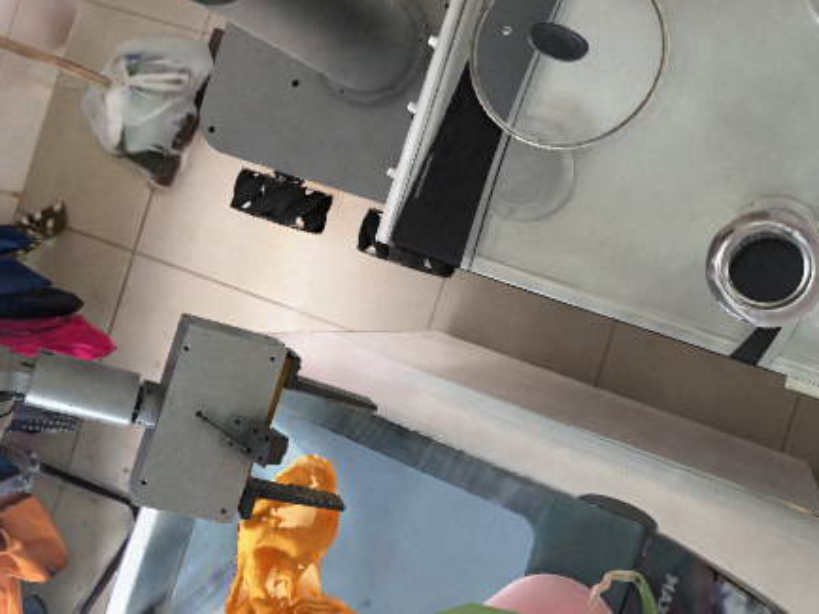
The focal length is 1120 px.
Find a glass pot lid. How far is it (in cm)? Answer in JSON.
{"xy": [559, 53], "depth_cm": 109.6}
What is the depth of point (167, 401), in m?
0.871
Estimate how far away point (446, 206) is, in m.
1.179
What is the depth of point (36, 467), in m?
2.307
